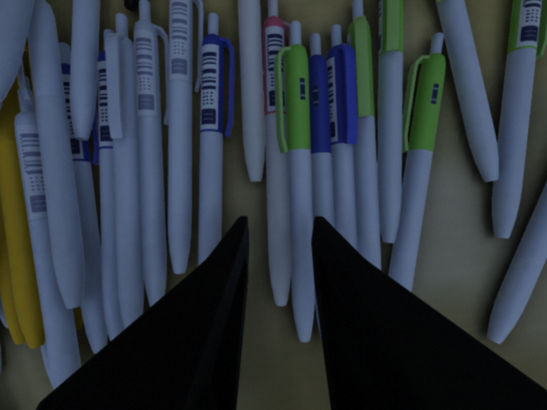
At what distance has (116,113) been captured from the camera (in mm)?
120

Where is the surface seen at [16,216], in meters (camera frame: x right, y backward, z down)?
(-0.107, -0.118, 0.005)

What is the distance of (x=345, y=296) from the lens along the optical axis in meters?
0.07

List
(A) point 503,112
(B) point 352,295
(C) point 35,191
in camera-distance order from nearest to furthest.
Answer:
(B) point 352,295, (C) point 35,191, (A) point 503,112

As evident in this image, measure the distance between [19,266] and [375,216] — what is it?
0.15 meters

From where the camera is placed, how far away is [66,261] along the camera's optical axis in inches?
4.44

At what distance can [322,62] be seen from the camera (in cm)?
13.2

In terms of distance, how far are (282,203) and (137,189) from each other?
65 millimetres

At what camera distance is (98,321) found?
12.8 cm

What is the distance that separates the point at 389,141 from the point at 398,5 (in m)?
0.06

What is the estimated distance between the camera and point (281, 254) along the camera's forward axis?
129mm

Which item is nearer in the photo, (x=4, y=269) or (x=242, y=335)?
(x=242, y=335)

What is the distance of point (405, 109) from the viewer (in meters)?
0.14

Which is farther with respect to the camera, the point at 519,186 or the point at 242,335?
the point at 519,186

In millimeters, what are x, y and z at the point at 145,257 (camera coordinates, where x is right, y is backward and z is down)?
(-57, -128, 24)

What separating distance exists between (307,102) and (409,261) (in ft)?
0.28

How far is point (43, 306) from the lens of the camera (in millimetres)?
117

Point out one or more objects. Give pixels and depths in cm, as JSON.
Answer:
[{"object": "white pen", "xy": [275, 227], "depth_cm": 12.9}]
